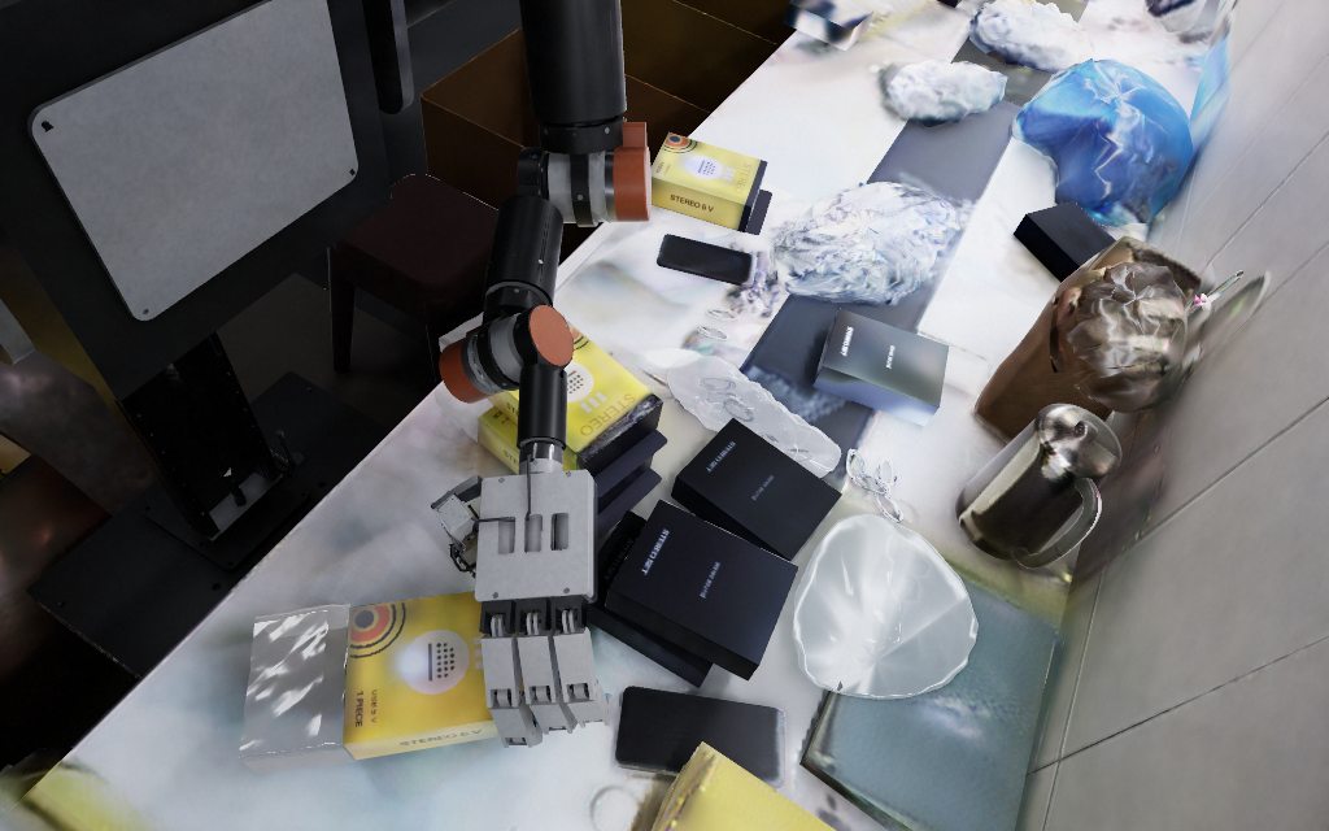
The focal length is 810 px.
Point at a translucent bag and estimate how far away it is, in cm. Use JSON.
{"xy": [905, 642], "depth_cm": 84.3}
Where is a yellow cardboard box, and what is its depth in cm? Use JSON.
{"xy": [431, 642], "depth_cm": 77.3}
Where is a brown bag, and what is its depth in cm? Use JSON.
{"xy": [1114, 336], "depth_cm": 101.5}
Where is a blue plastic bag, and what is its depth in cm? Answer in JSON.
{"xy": [1119, 116], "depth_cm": 147.8}
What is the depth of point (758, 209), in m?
1.382
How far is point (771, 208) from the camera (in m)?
1.392
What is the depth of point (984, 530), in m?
1.012
